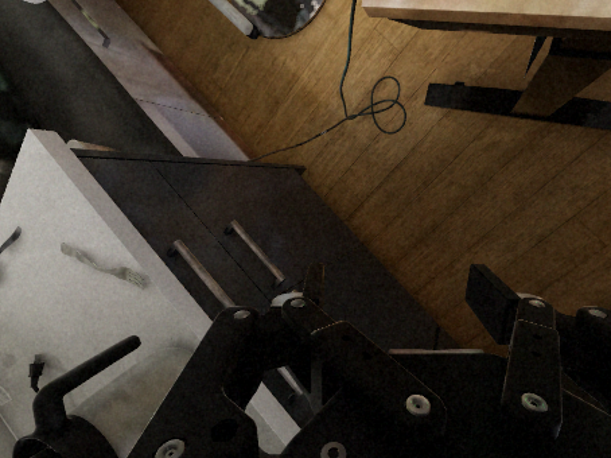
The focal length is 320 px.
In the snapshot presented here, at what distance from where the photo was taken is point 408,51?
1.12 meters

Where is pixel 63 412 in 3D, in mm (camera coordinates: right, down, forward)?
(-246, 193, 372)

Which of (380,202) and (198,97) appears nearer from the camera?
(380,202)

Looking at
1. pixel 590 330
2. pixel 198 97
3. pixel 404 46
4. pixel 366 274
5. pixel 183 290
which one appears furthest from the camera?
pixel 198 97

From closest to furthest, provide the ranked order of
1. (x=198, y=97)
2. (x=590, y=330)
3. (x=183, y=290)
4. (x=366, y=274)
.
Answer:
(x=590, y=330), (x=183, y=290), (x=366, y=274), (x=198, y=97)

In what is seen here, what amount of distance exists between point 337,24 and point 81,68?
0.87m

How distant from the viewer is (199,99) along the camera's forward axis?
5.029 ft

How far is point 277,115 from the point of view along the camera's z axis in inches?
55.64

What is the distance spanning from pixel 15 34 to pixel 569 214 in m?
1.94

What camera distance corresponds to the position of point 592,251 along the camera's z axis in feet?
3.00

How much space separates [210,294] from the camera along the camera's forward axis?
58.7 cm

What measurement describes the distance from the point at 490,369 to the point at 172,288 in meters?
0.51

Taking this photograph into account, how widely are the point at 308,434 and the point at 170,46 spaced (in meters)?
1.91

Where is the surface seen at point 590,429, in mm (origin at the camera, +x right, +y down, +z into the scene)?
(64, 45, 61)

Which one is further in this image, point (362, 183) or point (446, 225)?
point (362, 183)

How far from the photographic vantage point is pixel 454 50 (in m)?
1.04

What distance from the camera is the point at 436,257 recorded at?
3.824 feet

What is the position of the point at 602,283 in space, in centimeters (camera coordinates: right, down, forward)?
(99.1, 17.9, 91.2)

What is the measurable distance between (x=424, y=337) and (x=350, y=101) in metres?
0.91

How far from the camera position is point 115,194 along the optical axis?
0.63 m

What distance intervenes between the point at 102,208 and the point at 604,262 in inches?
53.07

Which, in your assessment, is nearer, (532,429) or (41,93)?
(532,429)

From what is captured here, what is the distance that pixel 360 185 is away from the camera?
4.189ft
